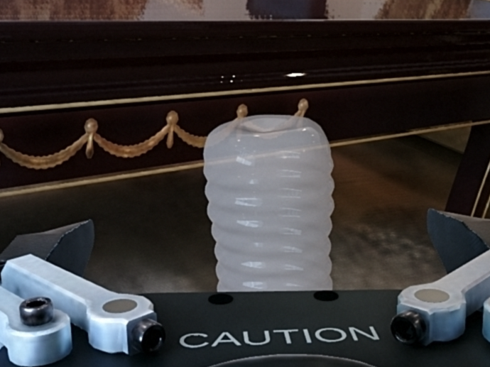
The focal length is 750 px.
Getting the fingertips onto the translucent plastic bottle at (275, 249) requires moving 0.9 cm right, 3.5 cm down and 6.6 cm forward.
